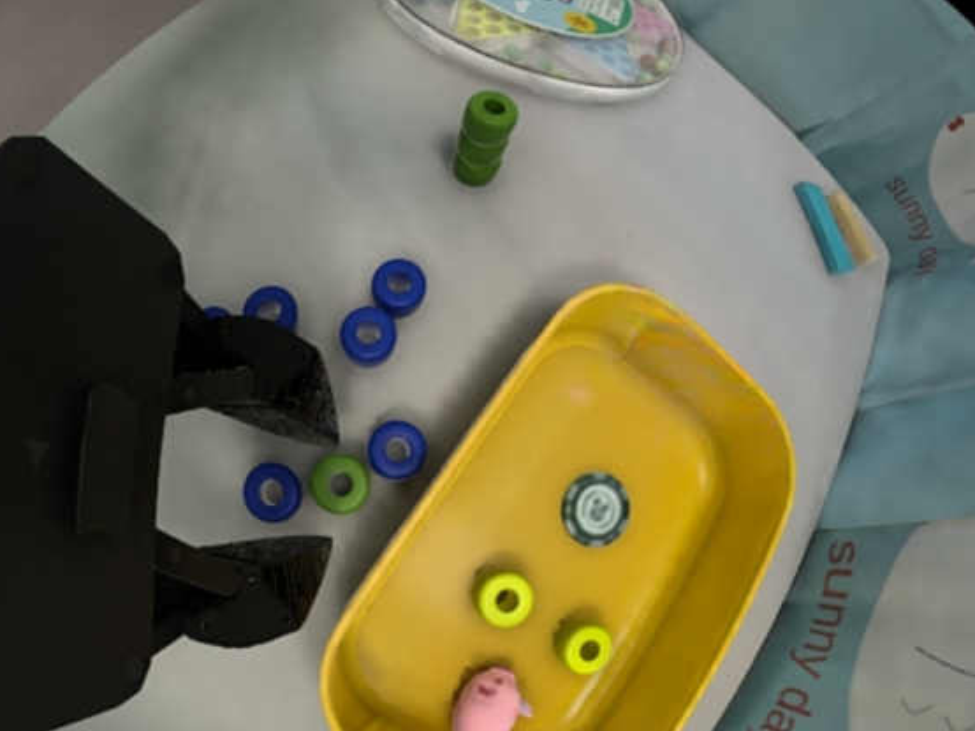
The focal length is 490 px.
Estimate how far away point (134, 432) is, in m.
0.06
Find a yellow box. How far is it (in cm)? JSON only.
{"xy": [382, 689], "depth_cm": 21.3}
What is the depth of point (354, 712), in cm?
18.3
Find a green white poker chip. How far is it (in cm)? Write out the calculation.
Position in the image: (606, 515)
Opposite edges: (595, 472), (595, 547)
Apparent size = 547 - 472 = 75 px
True size: about 4.0 cm
Distance from the camera = focal length * true size / apparent size = 490 * 4.0 / 75 = 26.1 cm
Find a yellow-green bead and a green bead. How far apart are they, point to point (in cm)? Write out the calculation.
Yellow-green bead: at (507, 615), depth: about 21.9 cm
Green bead: at (321, 485), depth: about 20.4 cm
Offset in the image plane: about 10.3 cm
Depth offset = 21.9 - 20.4 = 1.5 cm
Straight-line distance = sqrt(offset in the image plane^2 + depth offset^2) = sqrt(10.3^2 + 1.5^2) = 10.4 cm
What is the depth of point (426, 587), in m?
0.23
